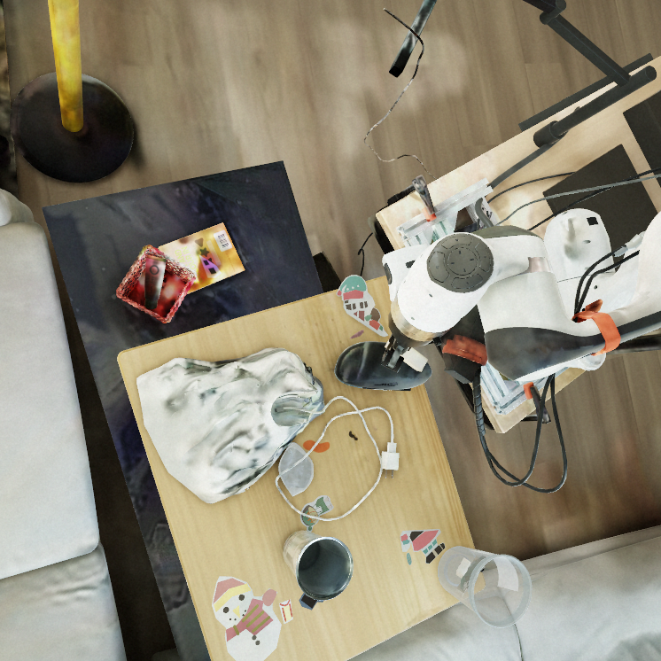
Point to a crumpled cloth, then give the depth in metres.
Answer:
(220, 402), 0.968 metres

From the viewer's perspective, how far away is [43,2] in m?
1.921

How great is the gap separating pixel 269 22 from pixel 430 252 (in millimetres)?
1795

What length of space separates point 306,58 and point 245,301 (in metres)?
1.054

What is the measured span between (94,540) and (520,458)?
60.18 inches

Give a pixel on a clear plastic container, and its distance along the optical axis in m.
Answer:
(457, 571), 1.064 m

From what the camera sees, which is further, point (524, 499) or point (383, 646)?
point (524, 499)

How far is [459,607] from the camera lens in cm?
192.0

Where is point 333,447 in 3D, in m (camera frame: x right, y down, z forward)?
(0.005, 0.204, 1.093)

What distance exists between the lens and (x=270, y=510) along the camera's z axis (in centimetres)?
104.4

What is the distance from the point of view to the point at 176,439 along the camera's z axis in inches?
38.50

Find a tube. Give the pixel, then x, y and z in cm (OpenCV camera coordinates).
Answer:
(154, 262), at (-41.0, -15.8, 146.6)

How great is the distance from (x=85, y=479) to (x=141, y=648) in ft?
2.319

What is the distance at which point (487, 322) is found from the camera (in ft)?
2.422

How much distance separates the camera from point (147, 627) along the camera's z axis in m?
1.828

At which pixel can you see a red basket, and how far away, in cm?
(169, 299), 154.6 cm

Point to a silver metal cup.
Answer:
(323, 573)

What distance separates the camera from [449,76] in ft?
7.846

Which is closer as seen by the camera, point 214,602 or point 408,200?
point 214,602

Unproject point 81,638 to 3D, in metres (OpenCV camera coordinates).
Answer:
(-0.548, 0.679, 1.382)

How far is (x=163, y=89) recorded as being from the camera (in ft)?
6.614

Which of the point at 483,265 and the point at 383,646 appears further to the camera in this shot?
the point at 383,646
